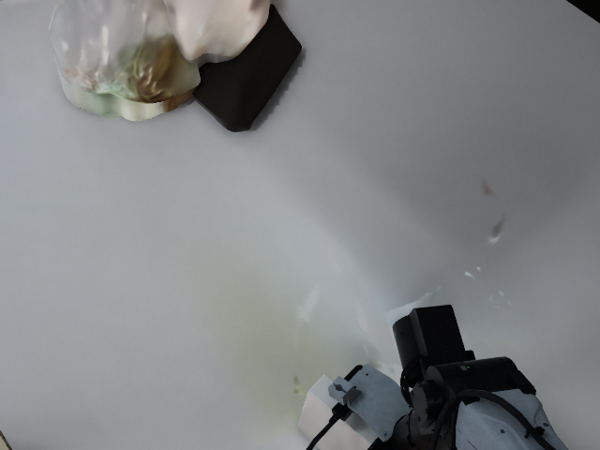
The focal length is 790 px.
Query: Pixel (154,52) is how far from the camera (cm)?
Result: 118.1
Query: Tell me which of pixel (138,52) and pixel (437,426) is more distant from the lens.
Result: pixel (138,52)
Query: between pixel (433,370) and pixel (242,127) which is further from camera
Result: pixel (242,127)
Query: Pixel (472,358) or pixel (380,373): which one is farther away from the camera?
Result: pixel (380,373)
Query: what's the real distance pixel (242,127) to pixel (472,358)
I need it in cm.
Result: 61.2
